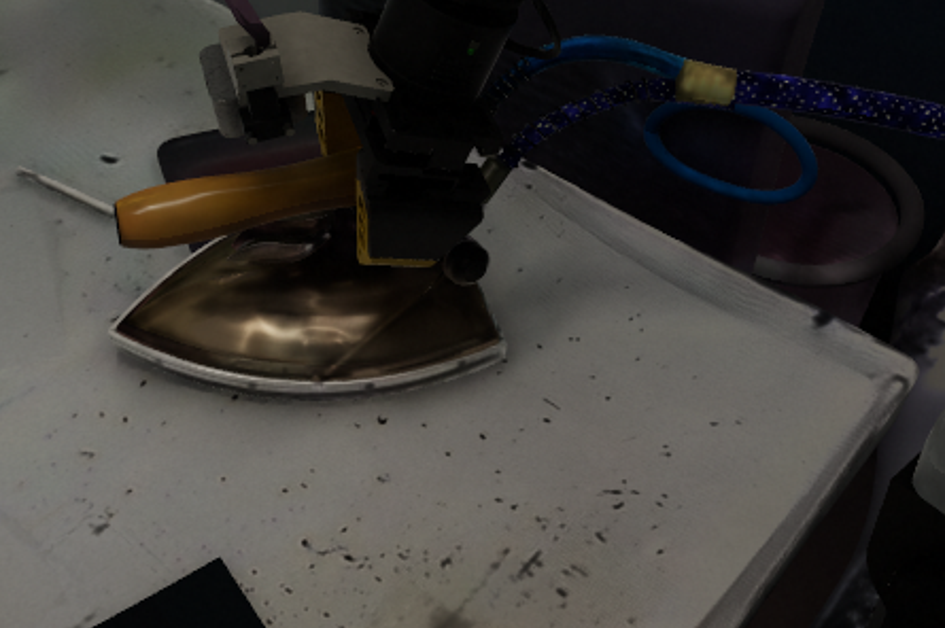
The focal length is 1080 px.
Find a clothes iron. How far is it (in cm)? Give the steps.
Location: (291, 232)
Opposite edges: (117, 319), (486, 250)
Size in the image = √((486 - 117)² + (319 - 250)²) = 375 px
Real size ≈ 20.4 cm
Distance = focal length · real size / size in the image = 1080 · 20.4 / 375 = 58.8 cm
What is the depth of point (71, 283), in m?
0.641
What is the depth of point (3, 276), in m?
0.643
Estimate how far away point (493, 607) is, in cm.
49.1
